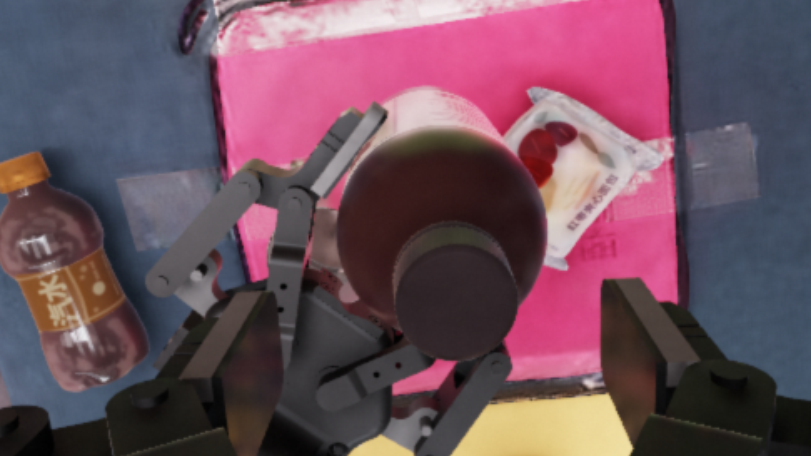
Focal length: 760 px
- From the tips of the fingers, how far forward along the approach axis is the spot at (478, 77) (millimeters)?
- 353 millimeters
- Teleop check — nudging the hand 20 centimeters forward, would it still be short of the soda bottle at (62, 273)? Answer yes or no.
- yes
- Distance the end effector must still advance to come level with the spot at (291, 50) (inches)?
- 13.9 inches
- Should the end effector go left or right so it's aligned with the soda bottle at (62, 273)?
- left
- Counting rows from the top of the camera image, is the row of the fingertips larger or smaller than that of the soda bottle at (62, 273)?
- larger
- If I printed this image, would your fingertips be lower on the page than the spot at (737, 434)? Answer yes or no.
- no
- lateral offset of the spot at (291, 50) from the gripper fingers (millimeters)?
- left: 95 millimeters
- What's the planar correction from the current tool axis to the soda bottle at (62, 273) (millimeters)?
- left: 234 millimeters, down: 106 millimeters
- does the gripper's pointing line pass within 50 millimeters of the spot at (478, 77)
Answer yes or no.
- yes
